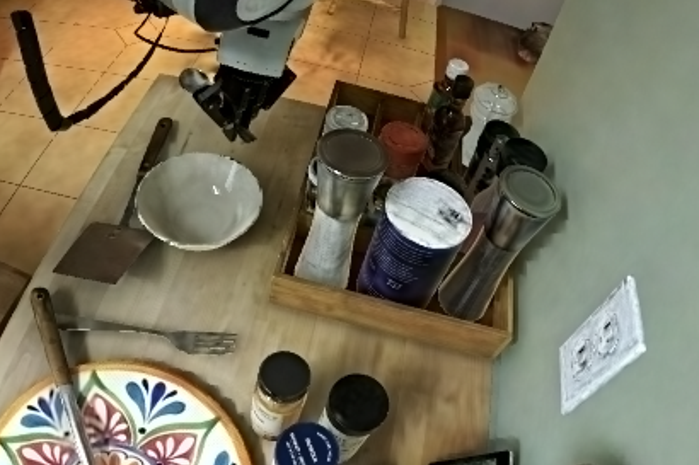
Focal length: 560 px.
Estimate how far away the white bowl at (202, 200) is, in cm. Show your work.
Real size ≈ 14.5 cm
Opposite edges: (134, 200), (262, 200)
Apparent size = 262 - 134 = 128 px
Depth = focal length × real size / apparent size = 560 × 14.5 / 128 = 63.4 cm
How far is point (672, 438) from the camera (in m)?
0.26
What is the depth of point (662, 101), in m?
0.35
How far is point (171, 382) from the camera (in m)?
0.53
